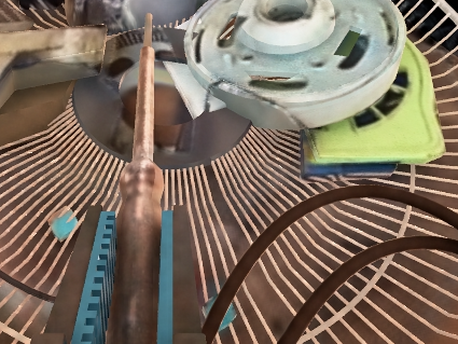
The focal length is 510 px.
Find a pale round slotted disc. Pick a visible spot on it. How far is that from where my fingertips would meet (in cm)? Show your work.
Where the fingertips would meet: pixel (138, 232), depth ≈ 14.2 cm
Pale round slotted disc: pixel (305, 28), depth ≈ 25.5 cm
Forward = object depth - fingertip depth = 25.5 - 14.2 = 11.3 cm
Right of the fingertips ≈ 7.6 cm
Down from the fingertips ≈ -7.9 cm
Total distance = sqrt(forward^2 + right^2 + down^2) = sqrt(11.3^2 + 7.6^2 + (-7.9)^2) = 15.7 cm
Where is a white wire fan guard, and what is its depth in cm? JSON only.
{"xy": [93, 102], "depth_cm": 24.6}
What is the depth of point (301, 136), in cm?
25.6
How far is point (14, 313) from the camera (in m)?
0.20
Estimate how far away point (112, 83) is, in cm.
25.4
